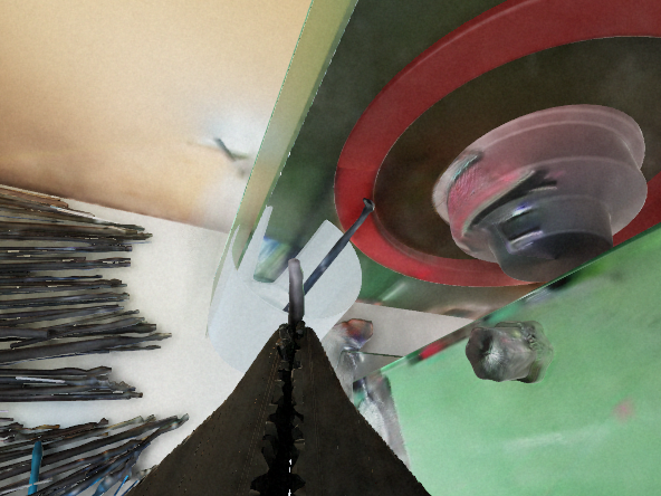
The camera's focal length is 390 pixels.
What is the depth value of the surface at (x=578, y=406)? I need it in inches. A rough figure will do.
6 in
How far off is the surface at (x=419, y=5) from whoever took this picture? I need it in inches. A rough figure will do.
6 in
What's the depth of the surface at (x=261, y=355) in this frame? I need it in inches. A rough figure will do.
3 in
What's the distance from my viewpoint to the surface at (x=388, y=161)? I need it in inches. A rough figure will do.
10 in
